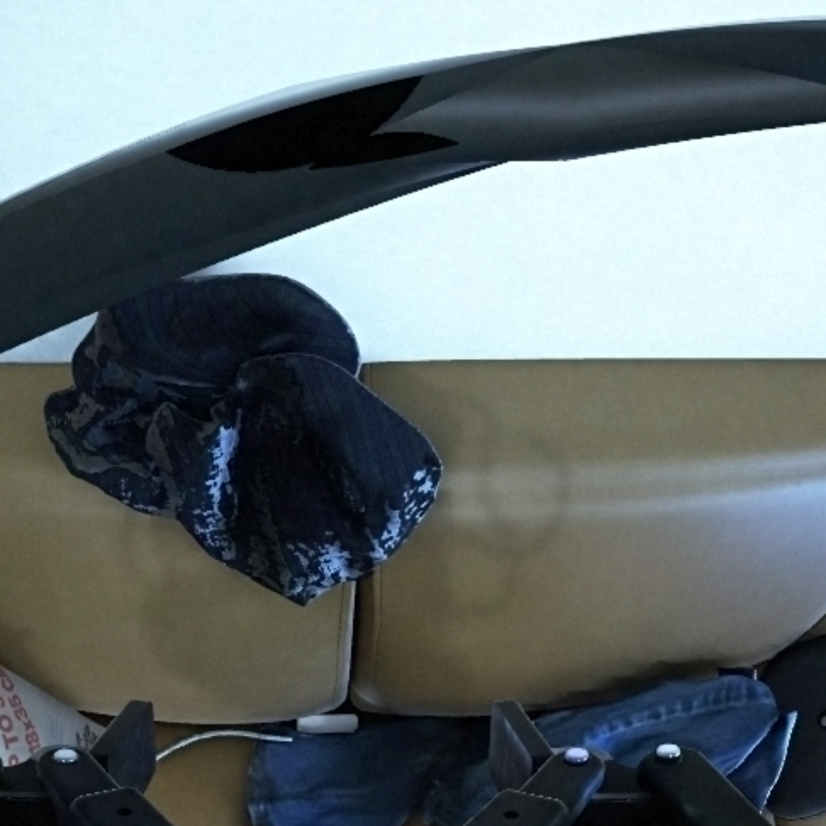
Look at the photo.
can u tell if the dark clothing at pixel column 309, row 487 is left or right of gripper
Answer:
I'd say left.
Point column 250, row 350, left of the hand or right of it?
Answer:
Should be left.
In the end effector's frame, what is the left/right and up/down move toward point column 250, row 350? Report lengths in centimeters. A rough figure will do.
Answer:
Go 4 centimeters left and 14 centimeters up.
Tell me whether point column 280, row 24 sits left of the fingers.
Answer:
Yes
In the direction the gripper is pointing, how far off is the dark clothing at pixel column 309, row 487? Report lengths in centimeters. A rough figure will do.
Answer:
Close to 21 centimeters.
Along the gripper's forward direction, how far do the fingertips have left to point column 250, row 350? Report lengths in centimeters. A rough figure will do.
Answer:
About 20 centimeters along the axis.
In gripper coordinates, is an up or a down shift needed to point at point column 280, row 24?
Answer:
The gripper should go up.
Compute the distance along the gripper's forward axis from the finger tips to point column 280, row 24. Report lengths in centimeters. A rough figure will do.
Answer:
10 centimeters in the pointing direction.
